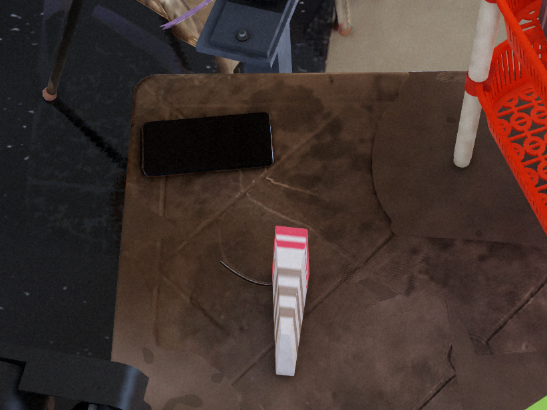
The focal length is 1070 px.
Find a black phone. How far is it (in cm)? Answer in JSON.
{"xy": [195, 139], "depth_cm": 124.7}
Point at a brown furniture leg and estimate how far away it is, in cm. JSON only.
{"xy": [60, 58], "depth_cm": 198.0}
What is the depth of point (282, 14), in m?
1.327
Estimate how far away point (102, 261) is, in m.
1.915
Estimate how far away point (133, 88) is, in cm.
210.1
